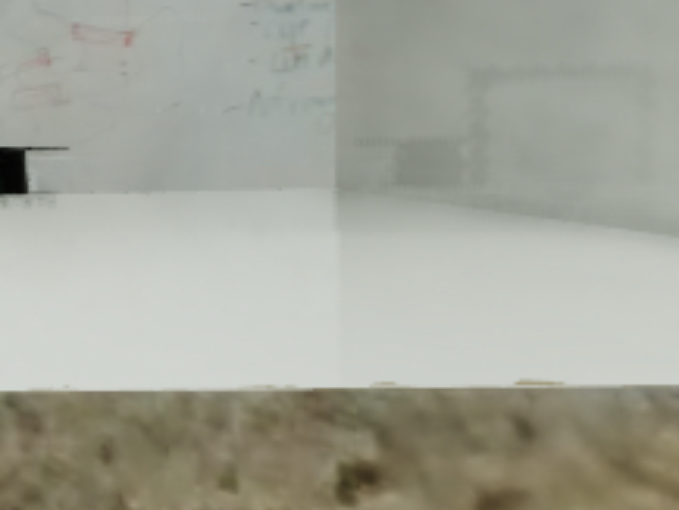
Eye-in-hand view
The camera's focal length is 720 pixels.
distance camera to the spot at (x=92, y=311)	7.3 centimeters
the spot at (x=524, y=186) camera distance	19.4 centimeters
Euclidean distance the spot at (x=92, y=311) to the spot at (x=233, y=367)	2.4 centimeters
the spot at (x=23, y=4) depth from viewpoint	101.4 centimeters
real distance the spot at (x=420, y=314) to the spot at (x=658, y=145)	8.9 centimeters
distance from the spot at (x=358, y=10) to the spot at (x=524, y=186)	14.9 centimeters
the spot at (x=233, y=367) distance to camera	5.6 centimeters
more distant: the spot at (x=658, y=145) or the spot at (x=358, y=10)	The spot at (x=358, y=10)
